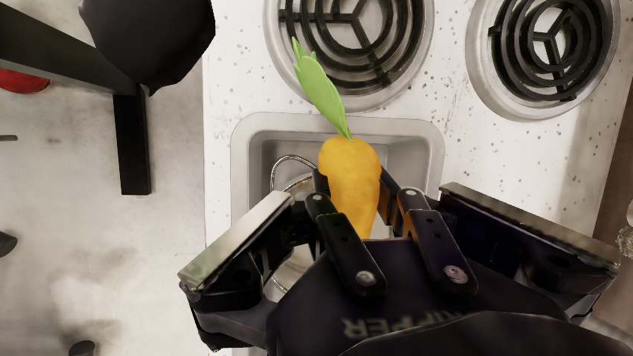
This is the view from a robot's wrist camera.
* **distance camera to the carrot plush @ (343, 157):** 15 centimetres.
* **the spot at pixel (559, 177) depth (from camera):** 27 centimetres.
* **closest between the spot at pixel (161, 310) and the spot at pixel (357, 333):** The spot at pixel (357, 333).
